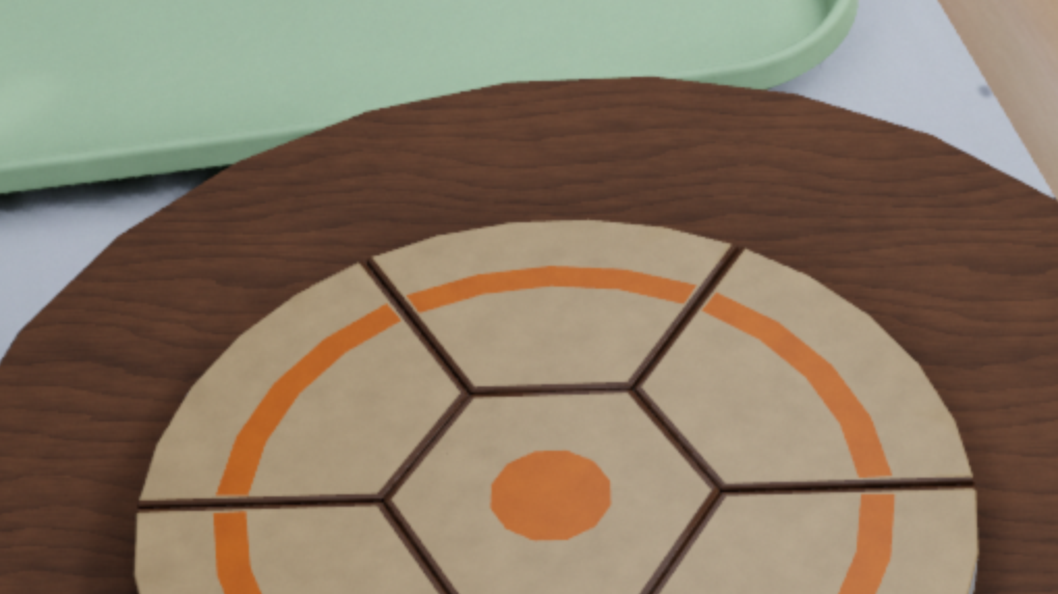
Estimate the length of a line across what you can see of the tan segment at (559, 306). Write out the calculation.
True span ≈ 4.8 cm
Edges: (400, 309), (696, 304)
Span in pixels = sqrt((696 - 400)^2 + (309 - 304)^2) = 296 px
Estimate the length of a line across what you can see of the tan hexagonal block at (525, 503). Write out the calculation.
True span ≈ 5.0 cm
Edges: (384, 505), (715, 501)
Span in pixels = sqrt((715 - 384)^2 + (505 - 501)^2) = 331 px
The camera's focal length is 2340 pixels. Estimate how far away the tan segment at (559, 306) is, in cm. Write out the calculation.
Depth = focal length * true span / span in pixels = 2340 * 4.8 / 296 = 37.9 cm
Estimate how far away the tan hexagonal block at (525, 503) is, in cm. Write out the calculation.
Depth = focal length * true span / span in pixels = 2340 * 5.0 / 331 = 35.3 cm
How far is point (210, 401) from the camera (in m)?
0.371
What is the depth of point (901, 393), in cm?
36.1
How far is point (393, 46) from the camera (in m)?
0.551
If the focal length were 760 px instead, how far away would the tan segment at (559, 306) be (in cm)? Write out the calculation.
Depth = focal length * true span / span in pixels = 760 * 4.8 / 296 = 12.3 cm
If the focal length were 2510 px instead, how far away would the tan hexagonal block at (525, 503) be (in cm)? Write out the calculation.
Depth = focal length * true span / span in pixels = 2510 * 5.0 / 331 = 37.9 cm
